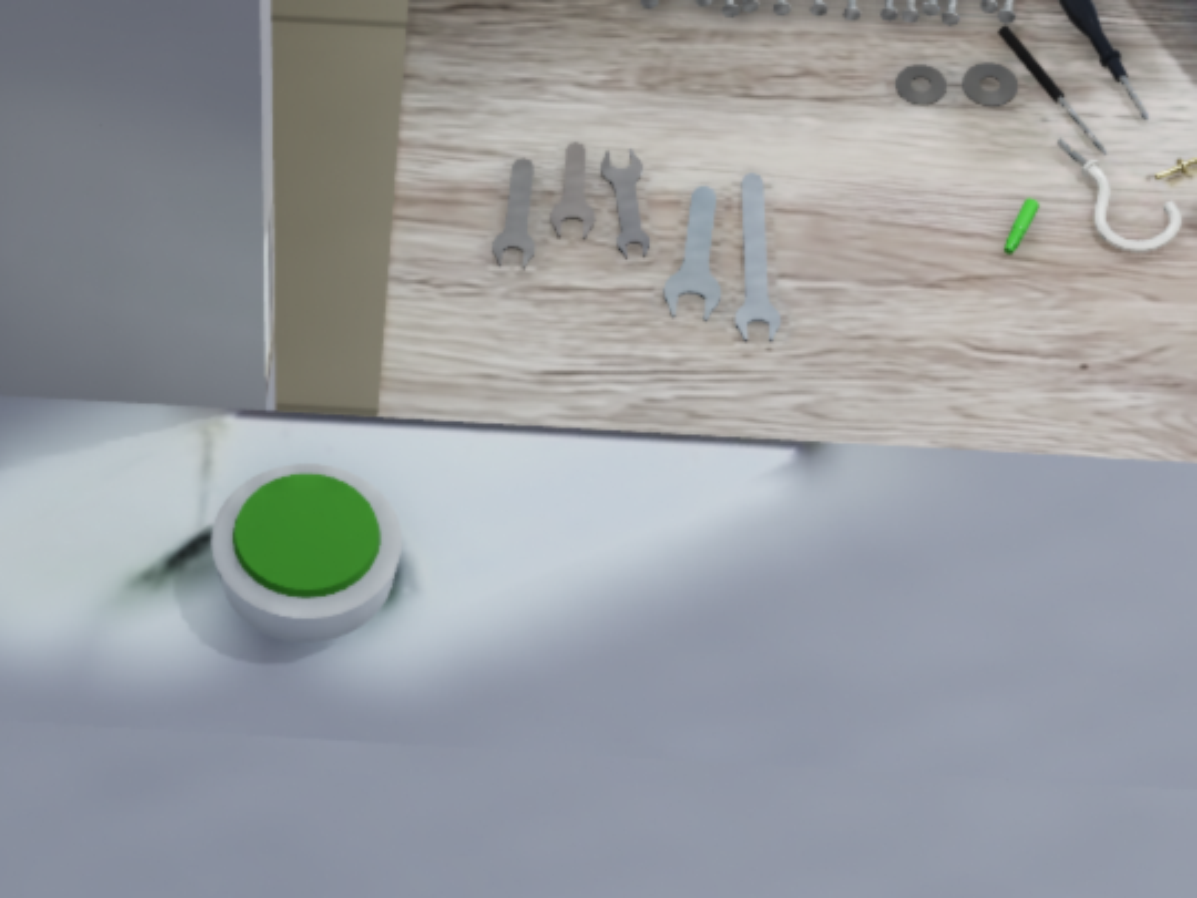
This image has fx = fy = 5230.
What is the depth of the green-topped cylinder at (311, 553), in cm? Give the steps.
Actual size ≈ 7.1 cm
Edges: (212, 553), (401, 553)
Size in pixels = 401 - 212 = 189 px
Distance from the camera = focal length × actual size / size in pixels = 5230 × 7.1 / 189 = 196.5 cm
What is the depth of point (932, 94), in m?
2.231
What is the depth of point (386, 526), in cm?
197.7
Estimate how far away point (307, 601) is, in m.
1.957
